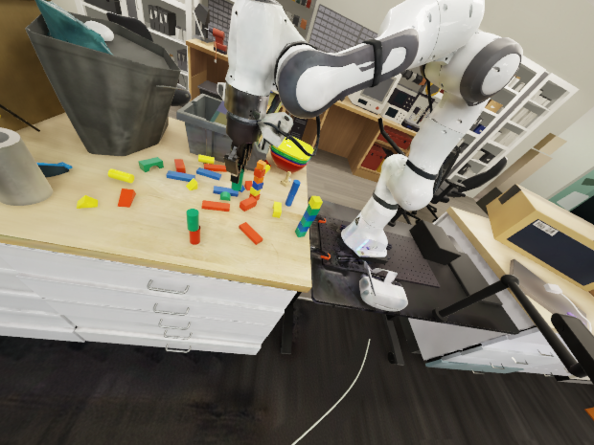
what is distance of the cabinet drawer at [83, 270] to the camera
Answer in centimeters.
57.5
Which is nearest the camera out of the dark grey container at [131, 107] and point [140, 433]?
dark grey container at [131, 107]
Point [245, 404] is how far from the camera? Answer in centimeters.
105.3
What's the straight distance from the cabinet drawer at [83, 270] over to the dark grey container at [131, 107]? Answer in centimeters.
51.5
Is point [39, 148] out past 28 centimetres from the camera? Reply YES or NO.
YES.
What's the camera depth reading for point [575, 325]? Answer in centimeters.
38.1
